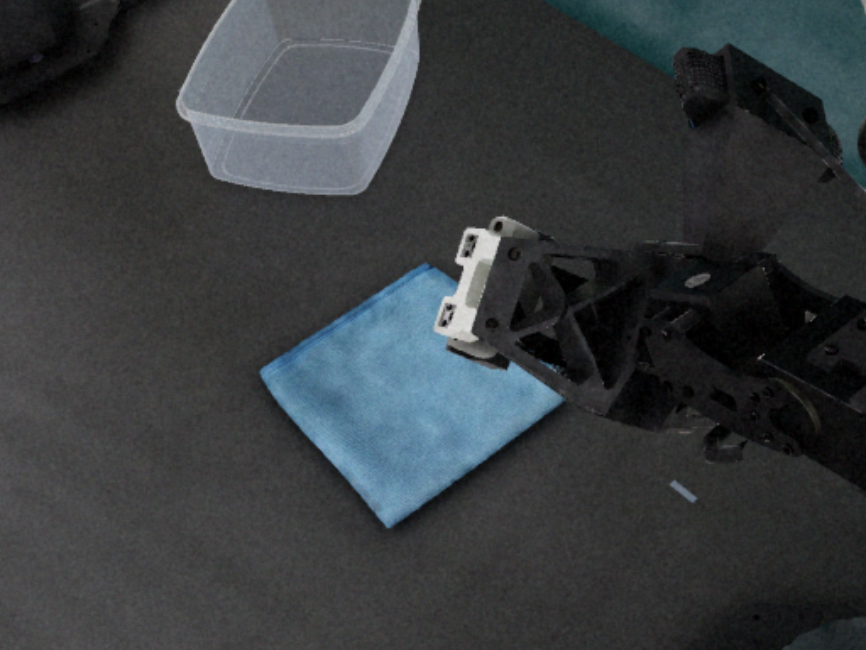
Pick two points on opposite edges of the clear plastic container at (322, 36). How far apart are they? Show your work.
Real size ≈ 17.1 cm
Edges: (194, 60), (410, 91)
Size in the image = √((410 - 194)² + (91 - 60)²) = 218 px
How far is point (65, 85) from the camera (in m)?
0.950
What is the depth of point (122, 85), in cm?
94.6
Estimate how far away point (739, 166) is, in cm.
41.9
